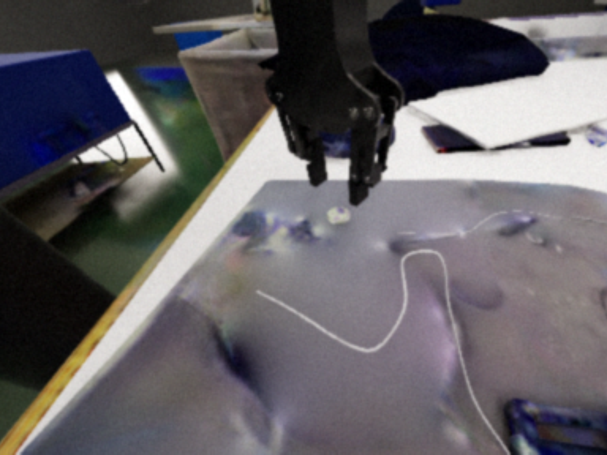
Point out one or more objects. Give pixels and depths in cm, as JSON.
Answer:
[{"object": "dark flat block", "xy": [441, 141], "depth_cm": 28.2}, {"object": "white square slab", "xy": [530, 112], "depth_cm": 29.9}, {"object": "dark navy cloth", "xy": [441, 43], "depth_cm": 44.9}]

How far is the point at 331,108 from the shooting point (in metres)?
0.133

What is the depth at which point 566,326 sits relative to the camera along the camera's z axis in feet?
0.388

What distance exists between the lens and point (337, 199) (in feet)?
0.772

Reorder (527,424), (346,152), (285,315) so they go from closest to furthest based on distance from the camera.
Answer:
1. (527,424)
2. (285,315)
3. (346,152)

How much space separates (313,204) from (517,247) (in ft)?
0.562

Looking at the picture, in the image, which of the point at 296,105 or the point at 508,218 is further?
the point at 508,218

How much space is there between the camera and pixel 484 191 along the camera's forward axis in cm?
21.2

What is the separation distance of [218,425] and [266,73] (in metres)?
0.817

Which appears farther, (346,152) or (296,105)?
(346,152)

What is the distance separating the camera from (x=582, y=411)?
0.087 metres

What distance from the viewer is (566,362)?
107mm

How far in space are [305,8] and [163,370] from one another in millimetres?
197

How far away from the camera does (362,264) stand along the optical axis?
0.174 meters

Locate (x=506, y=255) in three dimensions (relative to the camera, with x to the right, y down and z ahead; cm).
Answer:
(15.0, 2.0, 15.8)

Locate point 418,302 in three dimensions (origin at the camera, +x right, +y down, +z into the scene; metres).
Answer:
(0.074, 0.048, 0.145)

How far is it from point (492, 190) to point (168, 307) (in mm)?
289

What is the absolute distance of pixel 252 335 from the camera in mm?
150
